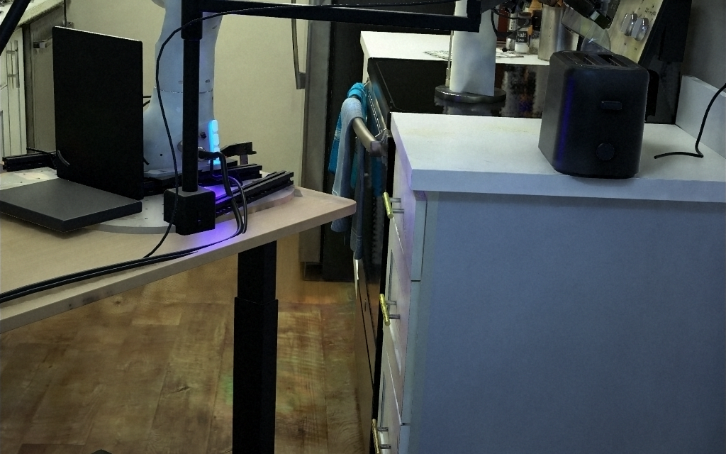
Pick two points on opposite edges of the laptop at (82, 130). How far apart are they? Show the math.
Real size ≈ 34.4 cm
Opposite edges: (65, 231), (100, 33)
Apparent size = √((100 - 65)² + (231 - 33)²) = 201 px
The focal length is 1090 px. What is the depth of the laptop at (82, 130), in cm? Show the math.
Depth = focal length · real size / apparent size = 1090 · 34.4 / 201 = 186.5 cm
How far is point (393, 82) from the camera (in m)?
2.724
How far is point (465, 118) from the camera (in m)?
2.339
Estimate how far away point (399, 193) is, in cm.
225.0
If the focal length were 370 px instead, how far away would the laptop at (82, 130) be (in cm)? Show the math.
Depth = focal length · real size / apparent size = 370 · 34.4 / 201 = 63.3 cm
